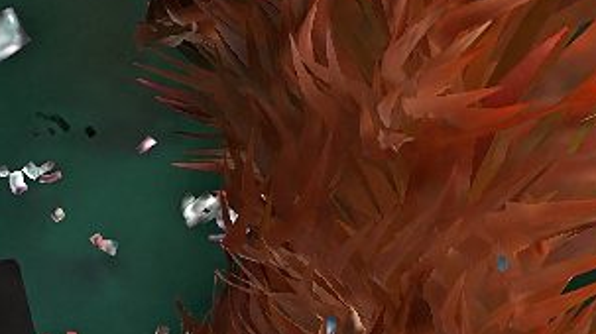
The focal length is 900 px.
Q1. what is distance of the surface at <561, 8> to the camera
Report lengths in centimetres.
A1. 18.8 centimetres, roughly.

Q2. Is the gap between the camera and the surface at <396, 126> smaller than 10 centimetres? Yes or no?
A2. No

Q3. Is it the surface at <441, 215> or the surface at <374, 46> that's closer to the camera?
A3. The surface at <441, 215>, by the look of it.

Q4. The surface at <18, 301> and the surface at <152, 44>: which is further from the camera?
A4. The surface at <152, 44> sits farther back.

